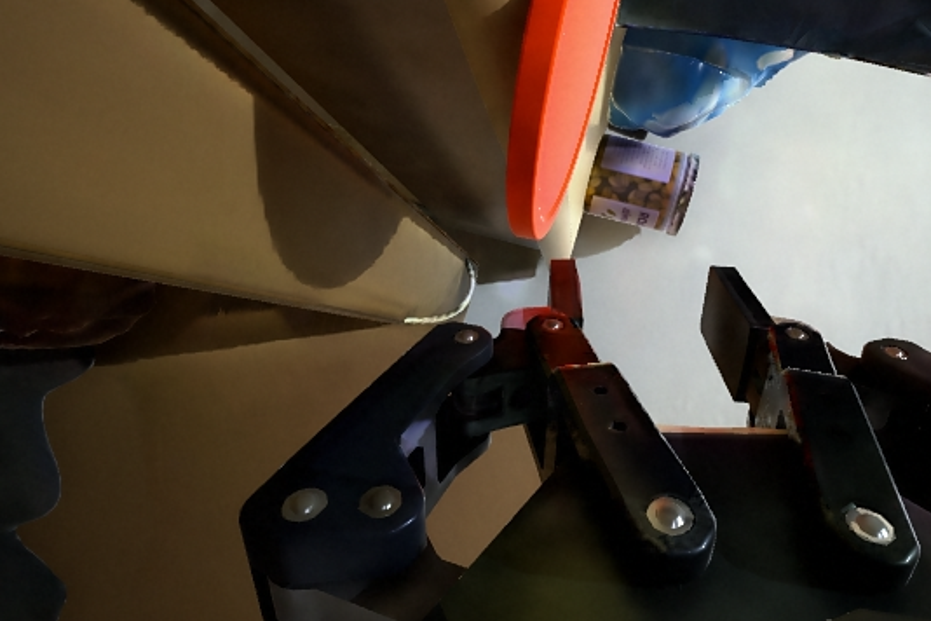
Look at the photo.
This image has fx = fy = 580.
**Question:** In the gripper's frame, what is the left/right and up/down move toward the orange-red disc at (564, 60)? Use inches.
**Answer:** 0.8 to the left, 2.4 up

**Question:** How far must you still advance to be level with the orange-red disc at (564, 60)? Use inches. Number only.
**Answer:** 1.5

**Question:** The lidded canister at (640, 173): how far in front of the fingers, along the direction the hand points? Use inches. Number only.
**Answer:** 15.8

**Question:** What about point (40, 341), within 14 in of the jaw tips? Yes or no?
**Answer:** yes

**Question:** gripper axis vs the lidded canister at (640, 173): inside 2 in? Yes or no?
**Answer:** no

**Question:** What's the range from the camera to point (107, 543)? Use inches. Number only.
**Answer:** 14.0

